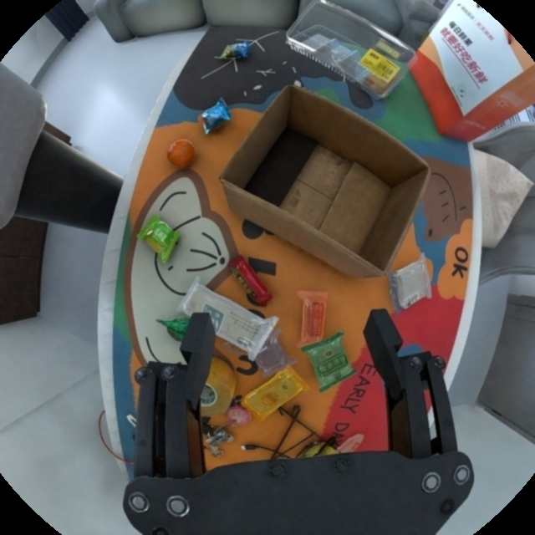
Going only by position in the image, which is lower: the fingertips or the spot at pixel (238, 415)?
The spot at pixel (238, 415).

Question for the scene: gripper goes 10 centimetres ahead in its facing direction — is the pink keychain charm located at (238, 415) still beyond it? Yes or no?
No.

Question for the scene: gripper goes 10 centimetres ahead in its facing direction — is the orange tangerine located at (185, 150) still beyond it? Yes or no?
Yes.

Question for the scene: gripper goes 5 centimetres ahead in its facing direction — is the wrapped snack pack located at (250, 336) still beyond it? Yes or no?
Yes.

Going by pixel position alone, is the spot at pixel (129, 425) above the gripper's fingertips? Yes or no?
No.

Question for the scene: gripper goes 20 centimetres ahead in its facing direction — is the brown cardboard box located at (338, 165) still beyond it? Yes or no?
Yes.

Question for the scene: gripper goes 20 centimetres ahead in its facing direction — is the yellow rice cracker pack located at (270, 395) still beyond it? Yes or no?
No.

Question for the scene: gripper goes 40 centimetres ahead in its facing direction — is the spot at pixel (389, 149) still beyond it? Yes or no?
No.

